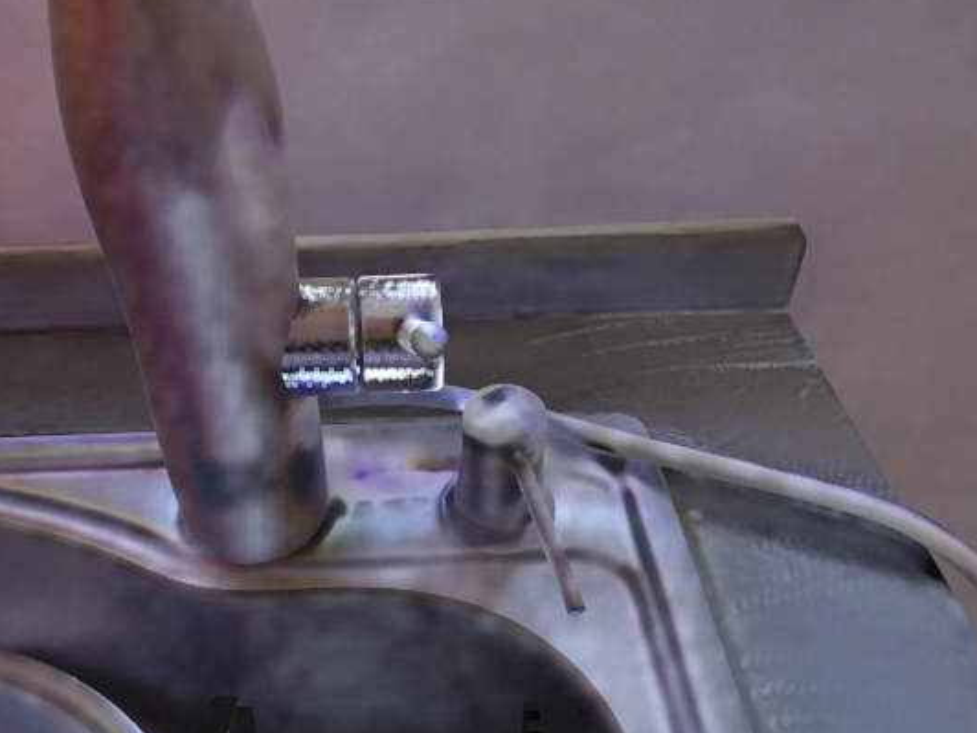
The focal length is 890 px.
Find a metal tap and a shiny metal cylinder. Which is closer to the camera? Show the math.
Metal tap: pixel (215, 118), depth: about 21.7 cm
Shiny metal cylinder: pixel (414, 309), depth: about 27.8 cm
Depths: 21.7 < 27.8
Closer: metal tap
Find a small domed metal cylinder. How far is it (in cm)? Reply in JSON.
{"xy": [491, 430], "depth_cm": 30.3}
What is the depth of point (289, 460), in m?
0.30
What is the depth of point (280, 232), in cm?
25.2
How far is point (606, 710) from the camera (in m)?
0.29
